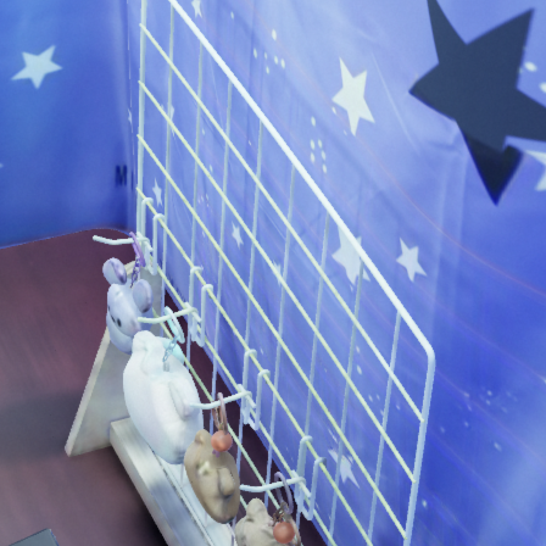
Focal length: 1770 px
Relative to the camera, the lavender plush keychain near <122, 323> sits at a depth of 1.43m.
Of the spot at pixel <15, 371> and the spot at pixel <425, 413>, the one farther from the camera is the spot at pixel <15, 371>.
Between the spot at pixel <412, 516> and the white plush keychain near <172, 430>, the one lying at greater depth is the white plush keychain near <172, 430>.
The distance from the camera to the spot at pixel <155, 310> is 1.50m.
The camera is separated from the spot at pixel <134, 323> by 1.43m.
